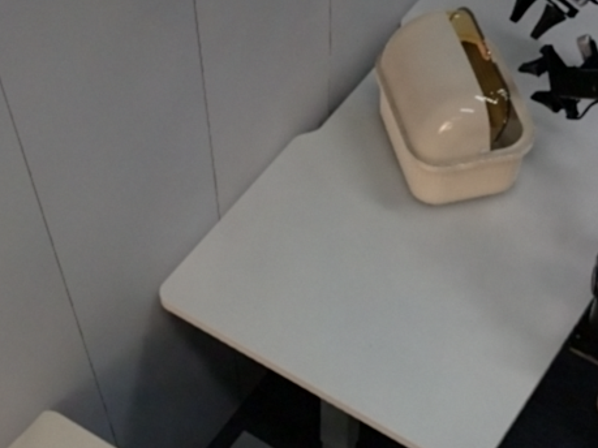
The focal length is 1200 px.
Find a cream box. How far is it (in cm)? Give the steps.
Location: (474, 146)
Edge pixels: (416, 17), (487, 194)
Span in pixels = √((487 − 416)² + (194 − 17)²) = 191 px
Real span ≈ 37.5 cm
Distance = focal length × real span / span in pixels = 1200 × 37.5 / 191 = 235.6 cm
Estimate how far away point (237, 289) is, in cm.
228.4
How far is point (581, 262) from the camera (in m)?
2.340
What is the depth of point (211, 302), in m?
2.266
